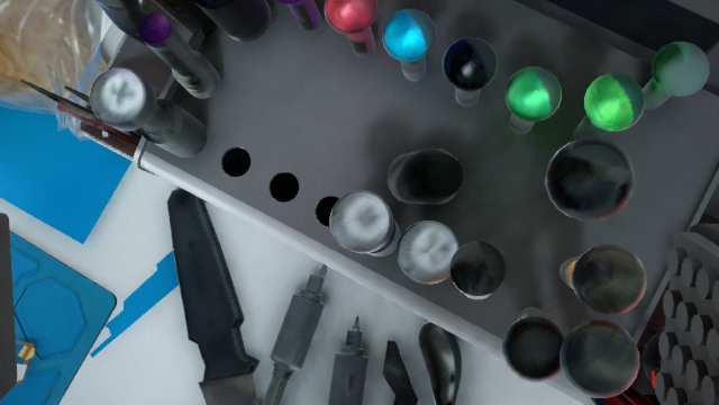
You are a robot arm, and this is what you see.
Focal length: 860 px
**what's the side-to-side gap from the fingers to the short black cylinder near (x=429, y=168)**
1.0 inches to the right.

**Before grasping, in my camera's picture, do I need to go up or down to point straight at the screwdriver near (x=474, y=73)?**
Up.

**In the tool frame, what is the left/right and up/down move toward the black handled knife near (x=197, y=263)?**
2.8 inches to the left and 3.1 inches down.

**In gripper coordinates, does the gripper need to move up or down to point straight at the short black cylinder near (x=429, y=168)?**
Down.

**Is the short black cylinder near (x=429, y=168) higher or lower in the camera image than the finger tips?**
Higher.

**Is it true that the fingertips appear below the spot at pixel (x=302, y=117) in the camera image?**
Yes.

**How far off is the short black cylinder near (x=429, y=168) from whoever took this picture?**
About 11.1 inches.

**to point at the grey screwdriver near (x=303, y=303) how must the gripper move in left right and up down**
0.8 inches to the left and 3.6 inches down.

